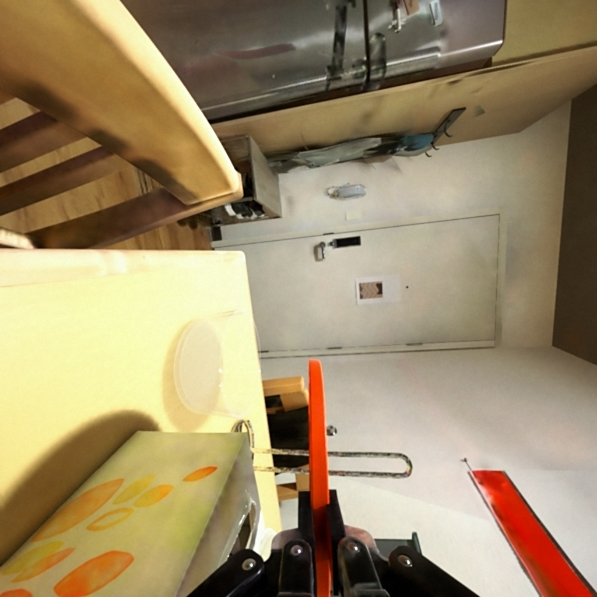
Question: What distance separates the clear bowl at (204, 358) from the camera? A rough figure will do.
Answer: About 0.29 m.

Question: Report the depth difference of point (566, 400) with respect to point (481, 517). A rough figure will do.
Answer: About 0.49 m.

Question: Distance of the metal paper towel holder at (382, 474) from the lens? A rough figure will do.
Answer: About 0.42 m.

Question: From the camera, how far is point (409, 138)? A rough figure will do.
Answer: About 1.37 m.

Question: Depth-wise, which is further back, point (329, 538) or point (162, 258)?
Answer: Point (162, 258).

